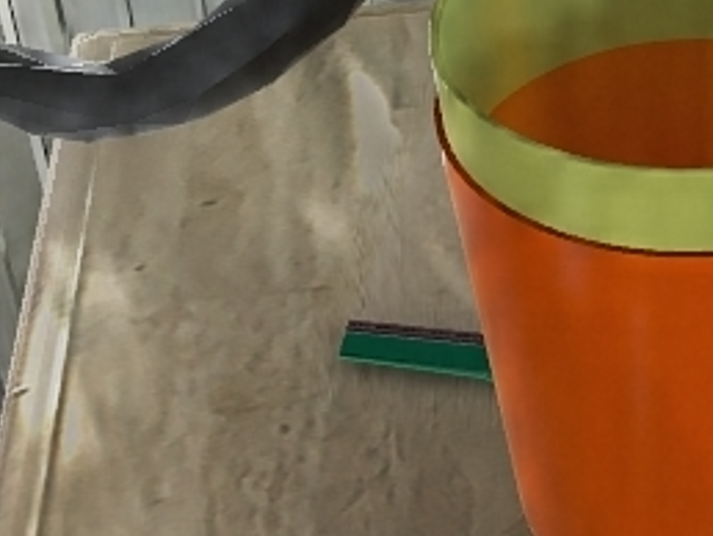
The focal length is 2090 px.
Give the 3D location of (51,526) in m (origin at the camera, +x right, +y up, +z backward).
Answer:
(-0.078, -0.066, -0.530)

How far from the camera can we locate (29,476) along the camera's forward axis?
548 mm

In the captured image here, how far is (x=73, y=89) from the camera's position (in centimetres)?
12.7

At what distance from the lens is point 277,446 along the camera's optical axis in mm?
544

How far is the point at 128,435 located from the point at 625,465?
0.249 meters

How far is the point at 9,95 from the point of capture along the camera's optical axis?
0.435ft

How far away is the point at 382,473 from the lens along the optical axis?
53.3 cm

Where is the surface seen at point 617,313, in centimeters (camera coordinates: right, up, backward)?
(3.7, -0.7, -30.1)

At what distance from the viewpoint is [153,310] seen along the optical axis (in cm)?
59.2

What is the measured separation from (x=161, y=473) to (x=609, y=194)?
0.275 m

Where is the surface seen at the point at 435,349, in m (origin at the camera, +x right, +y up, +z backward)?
(0.021, -0.022, -0.562)

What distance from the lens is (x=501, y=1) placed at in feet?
1.106

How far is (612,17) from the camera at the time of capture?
351 millimetres

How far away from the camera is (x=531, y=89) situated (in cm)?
35.1
